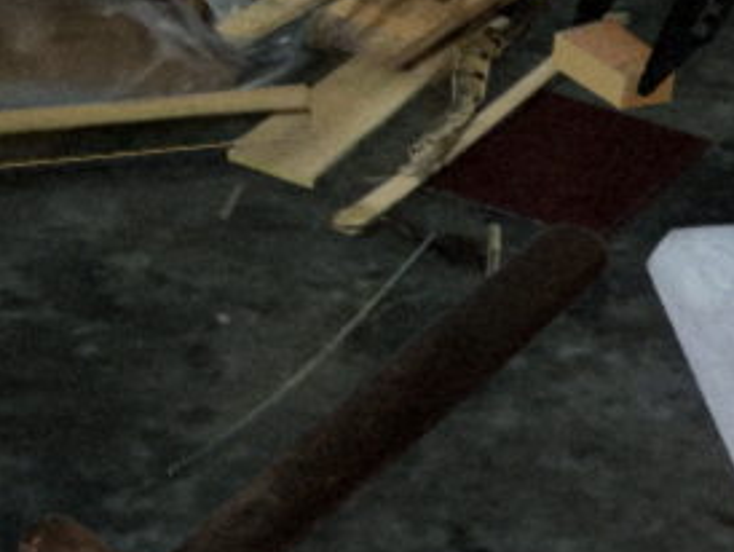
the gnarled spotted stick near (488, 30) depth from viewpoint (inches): 38.1
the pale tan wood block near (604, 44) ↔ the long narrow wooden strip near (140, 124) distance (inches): 8.6
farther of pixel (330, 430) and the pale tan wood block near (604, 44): pale tan wood block near (604, 44)
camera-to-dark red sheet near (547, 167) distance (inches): 35.1
